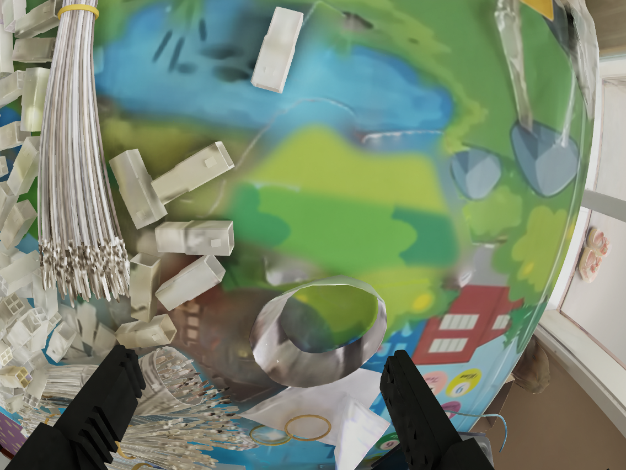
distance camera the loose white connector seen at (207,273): About 10.0 centimeters.
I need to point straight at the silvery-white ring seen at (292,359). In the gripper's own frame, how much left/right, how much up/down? Right: 1.2 centimeters and down: 1.8 centimeters.
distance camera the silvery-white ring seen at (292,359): About 11.1 centimeters.
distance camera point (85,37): About 8.2 centimeters.
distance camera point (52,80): About 8.1 centimeters.
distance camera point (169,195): About 9.5 centimeters.
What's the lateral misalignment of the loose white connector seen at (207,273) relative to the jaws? Left: 1.8 centimeters.
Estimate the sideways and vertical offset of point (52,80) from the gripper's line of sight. Left: 7.5 centimeters and up: 9.2 centimeters.
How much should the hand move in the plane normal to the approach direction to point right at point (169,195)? Left: 2.9 centimeters and up: 4.8 centimeters.
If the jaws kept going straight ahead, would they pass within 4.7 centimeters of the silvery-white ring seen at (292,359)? Yes.
